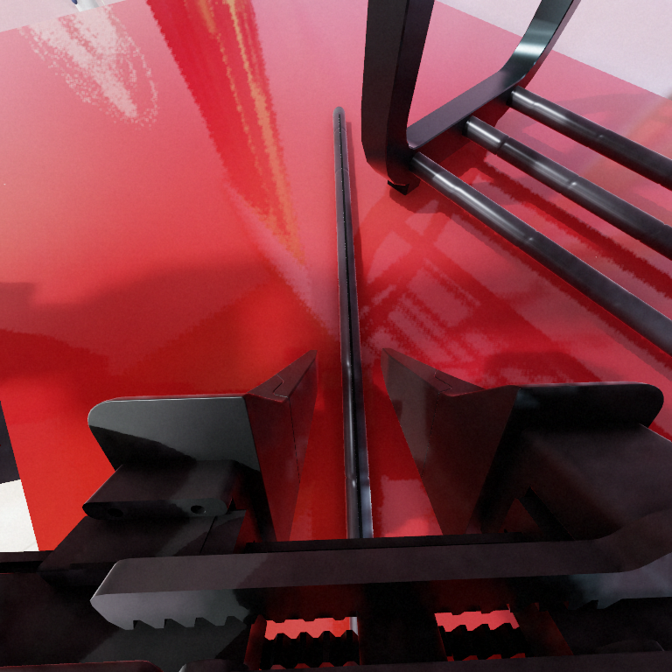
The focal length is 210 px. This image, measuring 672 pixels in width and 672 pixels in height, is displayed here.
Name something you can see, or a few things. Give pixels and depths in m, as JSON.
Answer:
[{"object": "black metal rack", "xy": [392, 138], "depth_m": 0.113}, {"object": "black metal rod", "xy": [353, 413], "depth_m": 0.100}]

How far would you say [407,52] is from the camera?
0.086 m

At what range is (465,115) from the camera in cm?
14.5

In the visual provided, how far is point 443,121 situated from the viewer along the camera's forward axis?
0.143m

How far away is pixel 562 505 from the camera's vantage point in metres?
0.034

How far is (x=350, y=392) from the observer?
104mm

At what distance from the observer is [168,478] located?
0.039 metres

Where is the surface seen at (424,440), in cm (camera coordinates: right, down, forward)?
(3.0, 3.5, 7.1)

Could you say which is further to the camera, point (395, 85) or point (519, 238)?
point (519, 238)

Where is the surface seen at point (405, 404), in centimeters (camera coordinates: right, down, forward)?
(2.7, 2.7, 8.3)

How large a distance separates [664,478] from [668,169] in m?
0.230

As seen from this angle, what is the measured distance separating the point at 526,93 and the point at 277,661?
0.309 m

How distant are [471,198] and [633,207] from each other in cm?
9.0

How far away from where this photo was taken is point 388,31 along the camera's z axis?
0.270ft

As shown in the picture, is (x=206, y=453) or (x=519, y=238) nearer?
(x=206, y=453)

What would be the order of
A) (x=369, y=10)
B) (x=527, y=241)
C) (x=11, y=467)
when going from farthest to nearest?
(x=11, y=467)
(x=527, y=241)
(x=369, y=10)

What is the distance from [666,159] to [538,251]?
122 mm

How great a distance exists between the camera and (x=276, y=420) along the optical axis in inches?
2.02
